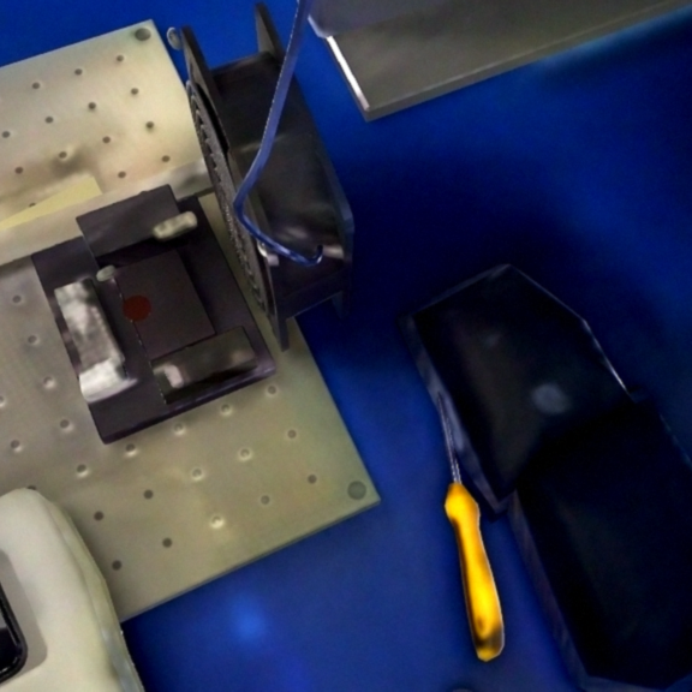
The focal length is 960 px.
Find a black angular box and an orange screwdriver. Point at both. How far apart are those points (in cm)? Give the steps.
Black angular box: at (522, 398), depth ≈ 48.3 cm
Orange screwdriver: at (484, 601), depth ≈ 45.4 cm
Gap across the image ≈ 9.7 cm
Depth gap = 48.3 - 45.4 = 2.9 cm
Distance = sqrt(gap across the image^2 + depth gap^2) = sqrt(9.7^2 + 2.9^2) = 10.1 cm
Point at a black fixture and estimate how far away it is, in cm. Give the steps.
Location: (144, 332)
Edge pixels: (106, 205), (191, 409)
Size in pixels = sqrt((191 - 106)^2 + (409 - 205)^2) = 221 px
Actual size ≈ 11.6 cm
Depth = focal length * actual size / size in pixels = 960 * 11.6 / 221 = 50.4 cm
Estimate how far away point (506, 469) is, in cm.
48.0
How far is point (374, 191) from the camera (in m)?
0.563
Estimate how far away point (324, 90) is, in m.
0.589
